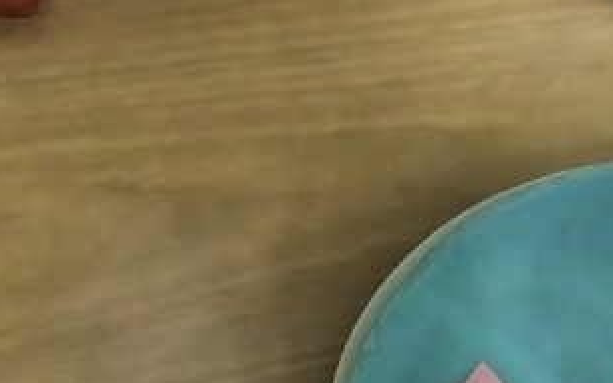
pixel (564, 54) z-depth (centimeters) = 27.1
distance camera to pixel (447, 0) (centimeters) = 26.4
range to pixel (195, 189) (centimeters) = 24.3
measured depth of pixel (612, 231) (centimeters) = 24.8
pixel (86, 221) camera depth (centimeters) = 23.4
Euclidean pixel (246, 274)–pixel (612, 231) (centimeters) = 12.4
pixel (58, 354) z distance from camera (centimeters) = 22.9
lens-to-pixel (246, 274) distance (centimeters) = 24.4
